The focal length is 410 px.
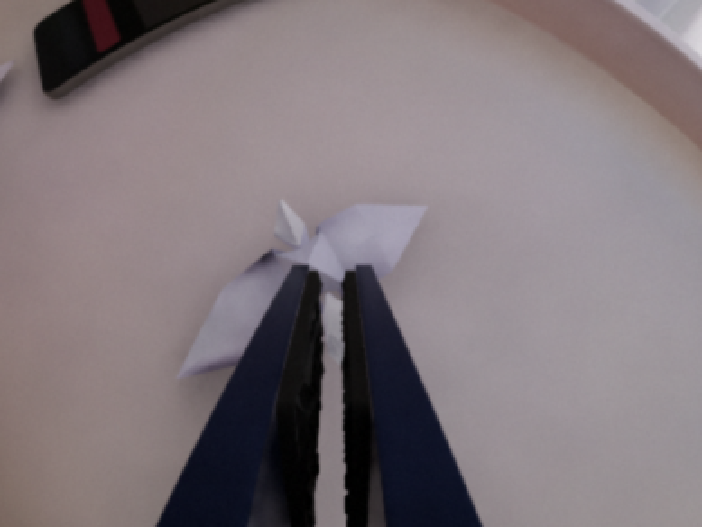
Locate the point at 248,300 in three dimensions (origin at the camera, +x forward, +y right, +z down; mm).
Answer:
(105, -27, 10)

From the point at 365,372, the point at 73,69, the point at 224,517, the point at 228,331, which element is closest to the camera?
the point at 224,517

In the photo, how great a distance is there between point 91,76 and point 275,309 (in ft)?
0.604

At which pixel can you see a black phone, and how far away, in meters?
[101,15], 0.167 meters

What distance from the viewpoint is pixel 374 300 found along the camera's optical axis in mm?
68

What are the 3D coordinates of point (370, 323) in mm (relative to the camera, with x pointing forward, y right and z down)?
(58, 3, 9)

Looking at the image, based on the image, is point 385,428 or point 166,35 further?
point 166,35

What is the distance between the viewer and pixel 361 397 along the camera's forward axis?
0.137ft

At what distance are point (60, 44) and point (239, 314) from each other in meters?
0.193

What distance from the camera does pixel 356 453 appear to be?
41mm

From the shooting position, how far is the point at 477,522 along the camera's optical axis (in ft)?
0.079

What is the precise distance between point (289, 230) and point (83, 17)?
0.200 metres

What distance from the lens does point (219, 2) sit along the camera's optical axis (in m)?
0.172

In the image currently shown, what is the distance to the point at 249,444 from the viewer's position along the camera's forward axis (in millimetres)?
33

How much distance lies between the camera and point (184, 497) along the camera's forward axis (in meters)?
0.026

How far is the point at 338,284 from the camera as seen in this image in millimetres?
103

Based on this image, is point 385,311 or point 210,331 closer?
point 385,311

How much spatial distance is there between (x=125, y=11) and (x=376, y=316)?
21.7 centimetres
